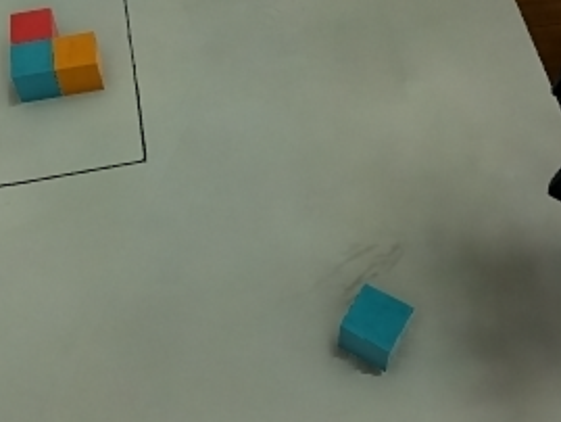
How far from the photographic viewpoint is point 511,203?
0.763 m

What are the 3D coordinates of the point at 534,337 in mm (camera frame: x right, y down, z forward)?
(190, 94, 704)

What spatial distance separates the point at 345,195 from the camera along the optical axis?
0.770m

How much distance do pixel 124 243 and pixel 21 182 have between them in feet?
0.383

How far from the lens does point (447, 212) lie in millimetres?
760

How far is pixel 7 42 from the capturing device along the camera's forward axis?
0.866m

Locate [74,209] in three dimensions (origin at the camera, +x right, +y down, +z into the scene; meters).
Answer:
(-0.181, -0.001, 0.765)

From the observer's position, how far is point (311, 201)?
76.7 centimetres

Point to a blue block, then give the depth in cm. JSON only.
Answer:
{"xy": [376, 322], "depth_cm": 66.7}

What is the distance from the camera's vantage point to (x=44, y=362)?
2.279 ft

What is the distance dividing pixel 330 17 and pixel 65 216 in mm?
325

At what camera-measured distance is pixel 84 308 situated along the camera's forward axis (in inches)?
28.27

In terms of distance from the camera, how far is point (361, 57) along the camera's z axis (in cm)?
84.7

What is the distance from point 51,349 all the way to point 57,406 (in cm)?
4.7
